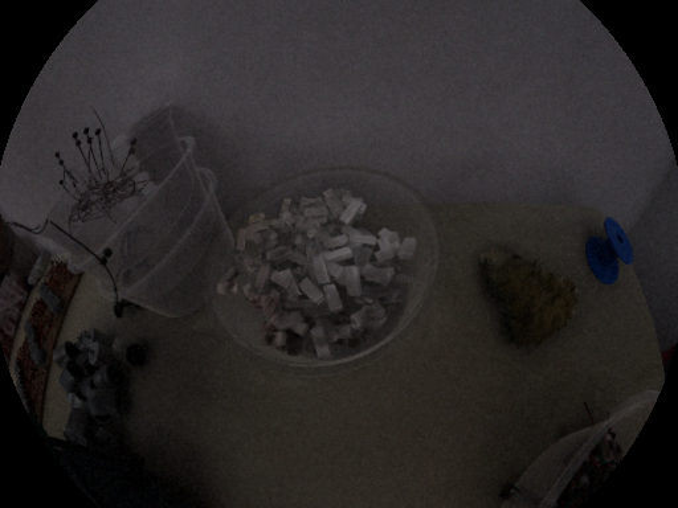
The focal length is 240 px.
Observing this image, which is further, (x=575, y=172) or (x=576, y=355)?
(x=575, y=172)

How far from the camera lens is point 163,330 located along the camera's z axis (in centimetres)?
16.6

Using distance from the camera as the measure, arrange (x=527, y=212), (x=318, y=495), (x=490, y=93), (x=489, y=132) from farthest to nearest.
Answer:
(x=527, y=212) → (x=489, y=132) → (x=490, y=93) → (x=318, y=495)

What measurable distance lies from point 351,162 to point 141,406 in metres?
0.27

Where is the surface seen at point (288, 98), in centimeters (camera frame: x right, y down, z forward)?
(-3.4, -10.4, 13.6)

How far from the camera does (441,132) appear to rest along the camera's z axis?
0.481 feet

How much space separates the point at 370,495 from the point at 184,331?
0.579ft

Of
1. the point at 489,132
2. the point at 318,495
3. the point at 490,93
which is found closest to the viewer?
the point at 318,495

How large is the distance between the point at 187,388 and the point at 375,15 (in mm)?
271

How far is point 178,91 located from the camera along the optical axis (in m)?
0.12

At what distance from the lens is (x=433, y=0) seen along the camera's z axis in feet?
0.24

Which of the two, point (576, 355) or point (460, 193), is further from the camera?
point (460, 193)

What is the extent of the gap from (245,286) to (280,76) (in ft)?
0.43

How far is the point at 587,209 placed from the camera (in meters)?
0.16

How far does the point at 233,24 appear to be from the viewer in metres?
0.09

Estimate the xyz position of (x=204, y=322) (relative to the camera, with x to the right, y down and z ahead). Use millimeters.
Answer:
(-106, 54, 165)

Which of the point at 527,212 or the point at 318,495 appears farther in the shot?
the point at 527,212

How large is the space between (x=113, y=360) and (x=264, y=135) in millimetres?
250

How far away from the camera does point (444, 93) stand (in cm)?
12.2

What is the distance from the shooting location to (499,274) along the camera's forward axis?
12.6cm

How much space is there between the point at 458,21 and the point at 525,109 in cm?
7.9

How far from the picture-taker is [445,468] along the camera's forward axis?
83 millimetres

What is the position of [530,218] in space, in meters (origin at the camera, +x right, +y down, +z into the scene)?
(0.170, -0.031, 0.166)
